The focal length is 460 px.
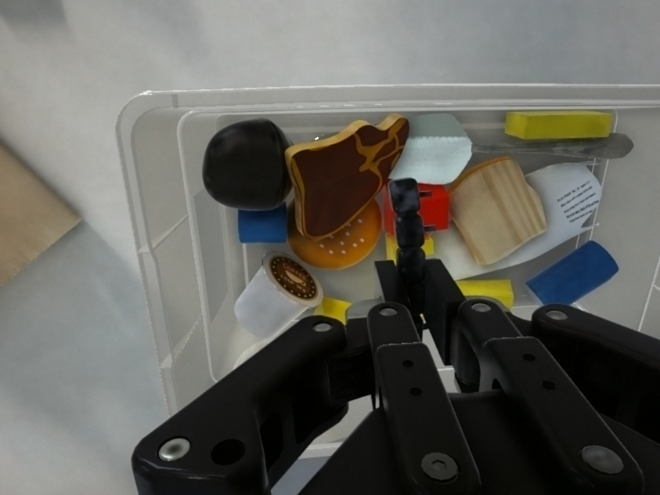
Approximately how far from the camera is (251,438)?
0.275 feet

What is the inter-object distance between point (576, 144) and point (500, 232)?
0.076 metres

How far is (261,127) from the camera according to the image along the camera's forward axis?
0.256m

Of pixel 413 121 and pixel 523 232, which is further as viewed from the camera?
pixel 523 232

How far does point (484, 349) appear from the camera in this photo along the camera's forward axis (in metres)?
0.105

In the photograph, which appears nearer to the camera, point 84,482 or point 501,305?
point 501,305

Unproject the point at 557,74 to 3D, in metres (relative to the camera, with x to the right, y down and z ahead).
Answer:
(0.155, -0.117, 0.306)

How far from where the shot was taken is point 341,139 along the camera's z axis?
0.870 ft

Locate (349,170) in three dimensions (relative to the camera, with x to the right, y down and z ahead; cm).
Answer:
(1.2, -4.7, 27.7)

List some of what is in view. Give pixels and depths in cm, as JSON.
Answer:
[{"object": "black toy", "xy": [252, 161], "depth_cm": 25.1}, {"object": "coffee pod", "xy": [280, 285], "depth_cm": 29.4}, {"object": "blue cylinder", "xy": [555, 279], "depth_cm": 33.5}, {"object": "toy steak", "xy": [342, 187], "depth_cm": 28.1}]

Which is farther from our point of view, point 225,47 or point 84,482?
point 84,482

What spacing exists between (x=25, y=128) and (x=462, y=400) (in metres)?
0.311

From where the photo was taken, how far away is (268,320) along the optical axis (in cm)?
30.6

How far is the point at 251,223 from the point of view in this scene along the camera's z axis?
0.291 metres

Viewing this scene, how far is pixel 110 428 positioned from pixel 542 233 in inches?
14.97

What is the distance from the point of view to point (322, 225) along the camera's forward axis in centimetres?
28.9

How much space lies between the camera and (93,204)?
0.313 m

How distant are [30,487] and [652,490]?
1.582ft
